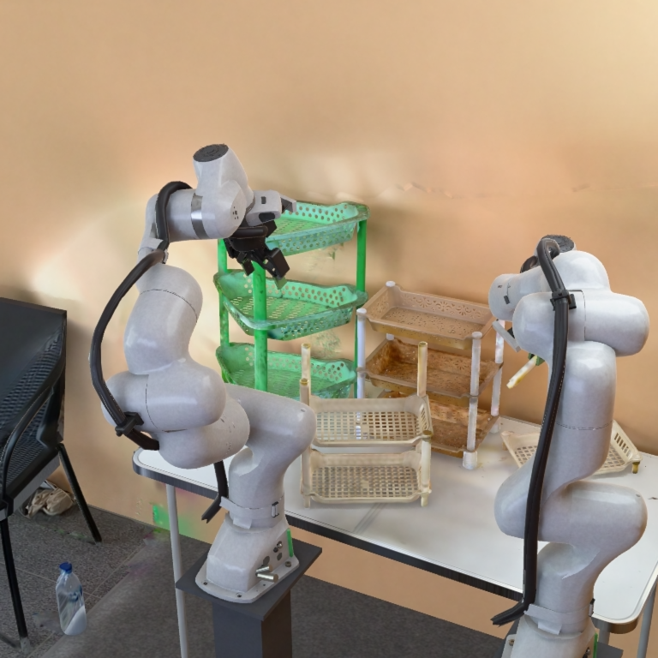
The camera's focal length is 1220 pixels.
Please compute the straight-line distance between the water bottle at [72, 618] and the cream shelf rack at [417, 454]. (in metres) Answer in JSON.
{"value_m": 1.19}
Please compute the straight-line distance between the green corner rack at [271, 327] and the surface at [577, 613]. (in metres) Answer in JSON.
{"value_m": 1.00}
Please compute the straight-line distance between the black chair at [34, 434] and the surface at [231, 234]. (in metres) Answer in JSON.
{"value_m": 1.51}
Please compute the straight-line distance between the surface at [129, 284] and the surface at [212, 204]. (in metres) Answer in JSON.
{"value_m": 0.26}
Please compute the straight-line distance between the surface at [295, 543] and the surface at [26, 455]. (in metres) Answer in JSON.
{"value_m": 1.21}
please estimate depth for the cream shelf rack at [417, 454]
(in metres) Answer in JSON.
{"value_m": 2.79}
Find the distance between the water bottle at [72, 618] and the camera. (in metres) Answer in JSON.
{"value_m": 3.37}
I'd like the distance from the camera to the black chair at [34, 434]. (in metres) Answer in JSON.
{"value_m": 3.54}
